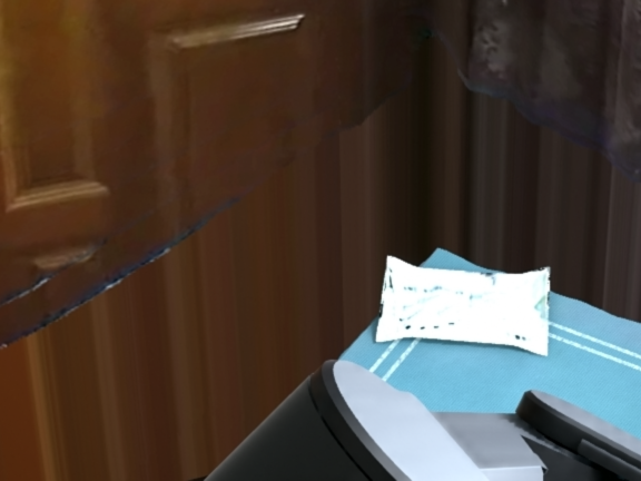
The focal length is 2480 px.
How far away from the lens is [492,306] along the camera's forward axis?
7.163ft

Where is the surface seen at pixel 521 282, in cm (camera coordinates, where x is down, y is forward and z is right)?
(3.7, 220.7, 17.9)

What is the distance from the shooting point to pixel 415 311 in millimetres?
2184

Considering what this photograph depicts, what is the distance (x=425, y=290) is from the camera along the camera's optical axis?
7.220ft

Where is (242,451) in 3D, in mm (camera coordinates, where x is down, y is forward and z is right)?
(103, 1215, -38)

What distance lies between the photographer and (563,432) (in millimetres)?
1526

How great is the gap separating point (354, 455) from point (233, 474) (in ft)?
0.24

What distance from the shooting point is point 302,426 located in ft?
3.89

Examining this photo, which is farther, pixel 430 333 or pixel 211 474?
pixel 430 333

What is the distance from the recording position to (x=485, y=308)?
218.2cm

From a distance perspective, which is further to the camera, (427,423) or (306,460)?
(427,423)

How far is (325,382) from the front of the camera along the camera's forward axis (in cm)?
119.4

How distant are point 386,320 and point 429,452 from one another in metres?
0.96

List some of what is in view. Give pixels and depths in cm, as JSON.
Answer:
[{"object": "white sachet", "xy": [524, 303], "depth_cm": 218.6}]

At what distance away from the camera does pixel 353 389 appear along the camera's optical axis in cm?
120.8

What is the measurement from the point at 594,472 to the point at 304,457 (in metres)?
0.39

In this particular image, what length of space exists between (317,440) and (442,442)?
10.3cm

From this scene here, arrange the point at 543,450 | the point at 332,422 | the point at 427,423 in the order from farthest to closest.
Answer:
the point at 543,450 > the point at 427,423 > the point at 332,422
